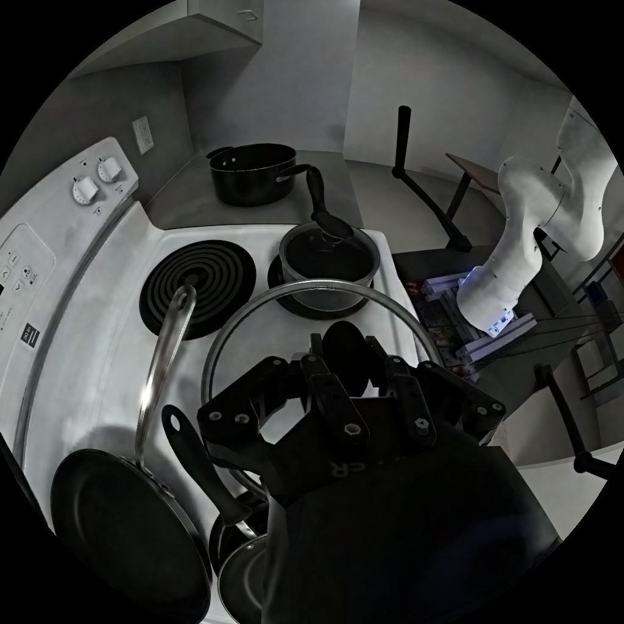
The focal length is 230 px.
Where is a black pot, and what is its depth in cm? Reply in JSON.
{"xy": [270, 180], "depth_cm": 46.3}
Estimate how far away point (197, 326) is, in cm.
38.0
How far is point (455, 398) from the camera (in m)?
0.098
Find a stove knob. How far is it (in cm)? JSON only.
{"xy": [87, 192], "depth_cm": 21.8}
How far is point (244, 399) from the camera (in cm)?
8.5
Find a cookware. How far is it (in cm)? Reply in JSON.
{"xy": [340, 240], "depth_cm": 30.9}
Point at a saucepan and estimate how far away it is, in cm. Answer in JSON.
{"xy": [318, 195], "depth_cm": 39.6}
